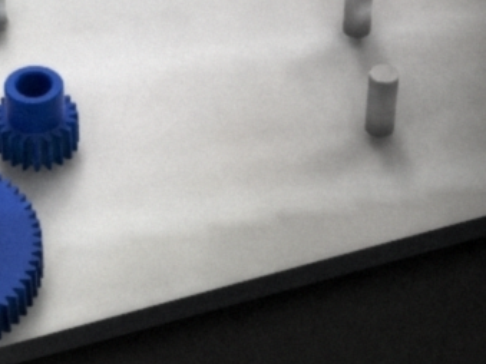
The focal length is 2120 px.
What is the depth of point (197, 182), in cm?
54.1
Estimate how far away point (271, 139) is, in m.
0.55
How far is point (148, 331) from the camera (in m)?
0.51
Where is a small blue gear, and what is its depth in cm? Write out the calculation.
Pixel: (22, 118)
Opposite edges: (35, 65), (35, 171)
Size in pixels = 171 − 65 = 106 px
True size ≈ 2.7 cm
Distance = focal length × true size / size in pixels = 2120 × 2.7 / 106 = 54.0 cm
